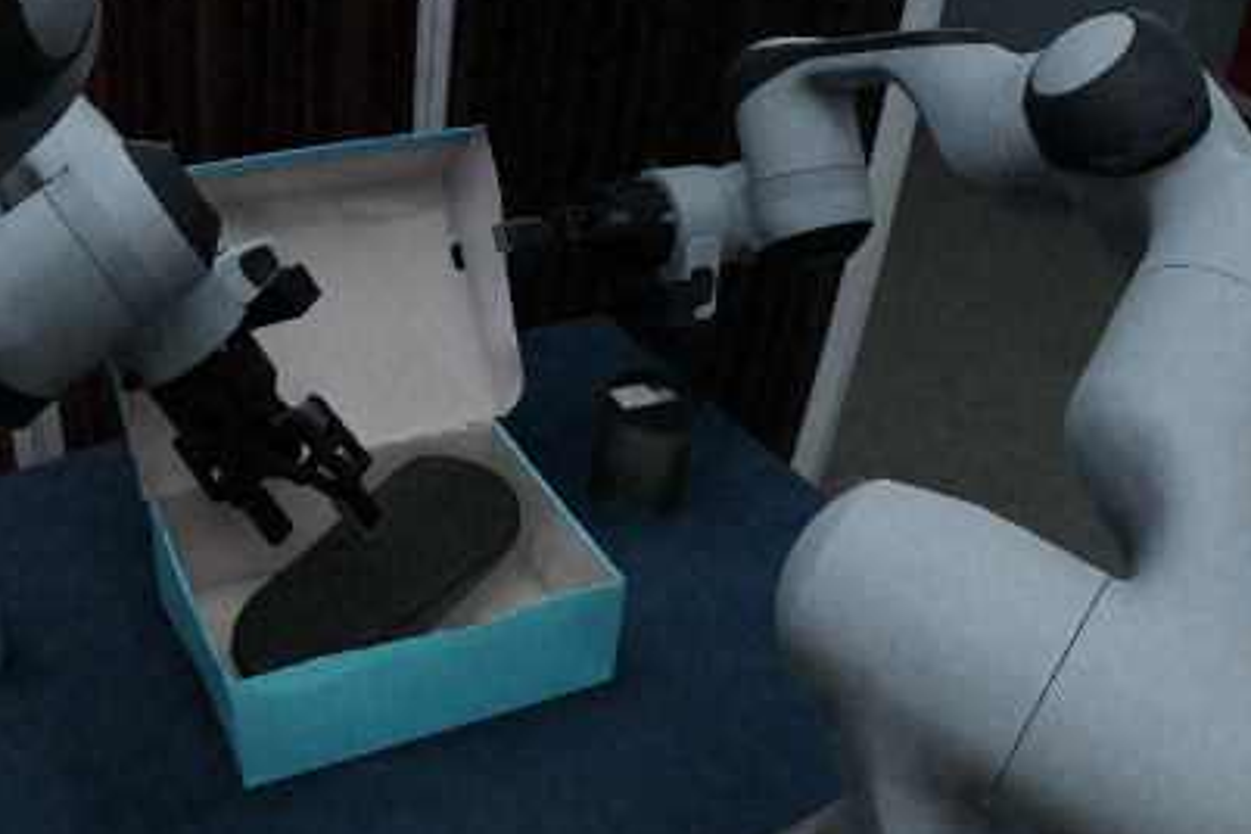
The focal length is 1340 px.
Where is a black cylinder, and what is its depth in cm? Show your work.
Position in the image: (645, 409)
Endpoints: (629, 518), (658, 370)
Size in the image = √((658 - 629)² + (518 - 370)²) = 151 px
Physical size ≈ 12.8 cm
Distance = focal length · physical size / size in the image = 1340 · 12.8 / 151 = 113.6 cm
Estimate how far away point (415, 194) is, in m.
1.039
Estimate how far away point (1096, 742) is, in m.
0.463
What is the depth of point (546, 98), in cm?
142.6
